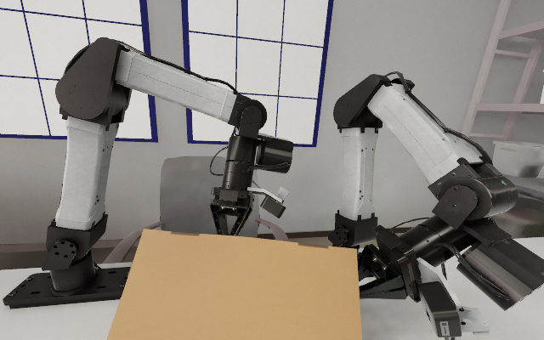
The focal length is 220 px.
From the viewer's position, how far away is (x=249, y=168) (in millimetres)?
407

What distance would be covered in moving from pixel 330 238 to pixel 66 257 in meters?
0.52

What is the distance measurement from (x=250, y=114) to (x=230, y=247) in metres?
0.22

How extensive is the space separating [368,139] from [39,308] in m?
0.70

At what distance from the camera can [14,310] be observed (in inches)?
15.71

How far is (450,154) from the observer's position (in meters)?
0.29

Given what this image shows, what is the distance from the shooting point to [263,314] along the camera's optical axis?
0.26 m

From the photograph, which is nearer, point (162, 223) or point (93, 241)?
point (93, 241)

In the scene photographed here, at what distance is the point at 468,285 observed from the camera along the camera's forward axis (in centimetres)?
53.1

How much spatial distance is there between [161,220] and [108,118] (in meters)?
0.79

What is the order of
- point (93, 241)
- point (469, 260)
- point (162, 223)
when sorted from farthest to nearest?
1. point (162, 223)
2. point (93, 241)
3. point (469, 260)

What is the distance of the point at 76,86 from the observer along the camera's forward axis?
31.5 cm

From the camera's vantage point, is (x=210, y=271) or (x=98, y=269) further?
(x=98, y=269)

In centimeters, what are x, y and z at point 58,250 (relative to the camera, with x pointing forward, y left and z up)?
(37.8, 36.8, -13.8)

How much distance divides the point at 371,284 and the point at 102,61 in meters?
0.49

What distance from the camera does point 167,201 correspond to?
40.14 inches

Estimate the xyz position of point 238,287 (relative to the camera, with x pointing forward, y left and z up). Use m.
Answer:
(0.276, 0.042, -0.148)

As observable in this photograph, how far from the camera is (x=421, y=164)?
0.33 meters

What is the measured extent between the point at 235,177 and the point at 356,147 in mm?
253

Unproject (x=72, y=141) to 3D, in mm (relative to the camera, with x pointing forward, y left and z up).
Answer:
(351, 319, 46)

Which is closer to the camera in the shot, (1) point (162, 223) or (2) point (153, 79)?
(2) point (153, 79)

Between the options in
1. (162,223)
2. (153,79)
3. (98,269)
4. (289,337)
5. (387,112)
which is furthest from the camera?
(162,223)

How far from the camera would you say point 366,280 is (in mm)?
526
